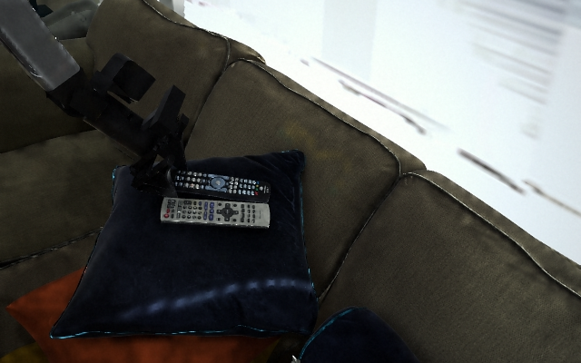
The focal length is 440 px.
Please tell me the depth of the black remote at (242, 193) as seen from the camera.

82.1 cm.

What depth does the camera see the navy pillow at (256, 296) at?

73.2 cm.

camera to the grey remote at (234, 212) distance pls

79.6 cm.

